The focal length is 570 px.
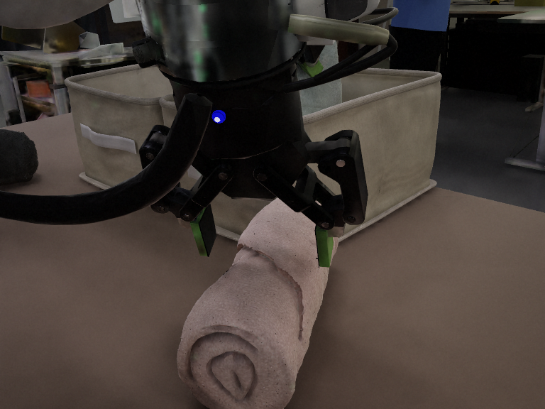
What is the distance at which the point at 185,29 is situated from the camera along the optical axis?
271mm

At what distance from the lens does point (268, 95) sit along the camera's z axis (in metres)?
0.307

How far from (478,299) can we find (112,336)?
31.5 cm

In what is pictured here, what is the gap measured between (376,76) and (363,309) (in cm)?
38.4

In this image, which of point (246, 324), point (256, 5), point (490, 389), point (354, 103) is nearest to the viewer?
point (256, 5)

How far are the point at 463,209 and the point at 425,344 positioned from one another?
10.94 inches

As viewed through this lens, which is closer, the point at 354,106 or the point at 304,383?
the point at 304,383

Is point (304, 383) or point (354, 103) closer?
point (304, 383)

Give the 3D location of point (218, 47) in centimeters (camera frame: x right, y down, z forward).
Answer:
(-2.6, -7.6, 27.4)

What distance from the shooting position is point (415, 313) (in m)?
0.481

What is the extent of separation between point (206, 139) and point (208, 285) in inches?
9.64

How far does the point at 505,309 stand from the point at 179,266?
31.0cm

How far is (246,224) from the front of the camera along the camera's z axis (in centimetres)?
61.1

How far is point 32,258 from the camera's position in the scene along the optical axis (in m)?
0.613

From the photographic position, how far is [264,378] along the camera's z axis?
352 mm

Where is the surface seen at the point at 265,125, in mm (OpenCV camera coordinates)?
(-4, -44, 314)

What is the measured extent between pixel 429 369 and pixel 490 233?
24.9cm

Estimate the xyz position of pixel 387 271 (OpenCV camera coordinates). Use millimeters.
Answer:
(111, 65, 548)

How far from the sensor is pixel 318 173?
1.818 ft

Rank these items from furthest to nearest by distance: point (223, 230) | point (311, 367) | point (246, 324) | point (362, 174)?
point (223, 230) → point (311, 367) → point (362, 174) → point (246, 324)

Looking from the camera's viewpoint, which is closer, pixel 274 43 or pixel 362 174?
pixel 274 43

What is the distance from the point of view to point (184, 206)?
39.7 centimetres

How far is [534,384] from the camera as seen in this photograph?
394mm
